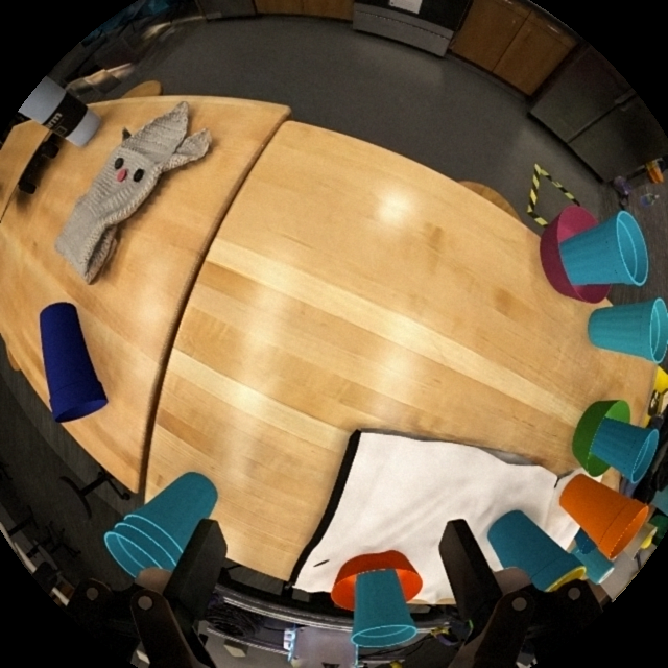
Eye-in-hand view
**Question:** Please give distance of the orange bowl @ (339, 589) from the grey knitted cloth @ (93, 246). Don't use digits.
**Answer:** Fifty-six centimetres

**Question:** Are the camera and the spot at (296, 338) separated by more than 50 centimetres?
**Answer:** Nope

**Question:** Checking: how far is the spot at (413, 559) from the dark blue cup @ (57, 320)? Don't use digits.
**Answer:** Fifty-eight centimetres

**Question:** Estimate how far from the lens the dark blue cup @ (57, 320) is. Don't use digits.
**Answer:** Twenty-one centimetres

**Question:** If I'm looking through this camera, how far away is the orange bowl @ (339, 589)? Don't use digits.
**Answer:** Twenty-five centimetres

**Question:** please estimate depth for the grey knitted cloth @ (93, 246)
Don't use digits.
**Answer:** Twenty-three centimetres

